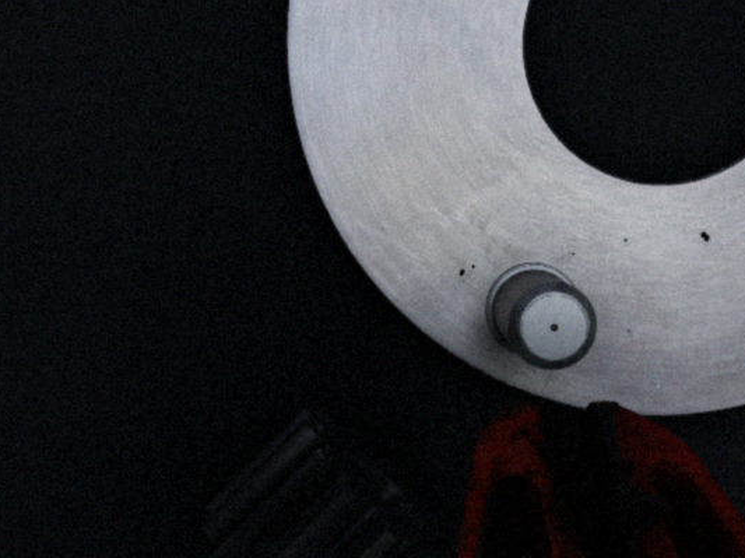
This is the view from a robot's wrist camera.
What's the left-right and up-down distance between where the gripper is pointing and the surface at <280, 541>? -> 3 centimetres to the left, 5 centimetres down
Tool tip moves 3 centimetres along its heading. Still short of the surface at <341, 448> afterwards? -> yes
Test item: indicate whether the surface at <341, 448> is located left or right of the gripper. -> left
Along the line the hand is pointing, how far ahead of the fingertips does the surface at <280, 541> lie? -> 4 centimetres
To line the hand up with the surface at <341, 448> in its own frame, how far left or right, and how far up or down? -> 3 centimetres to the left, 5 centimetres down
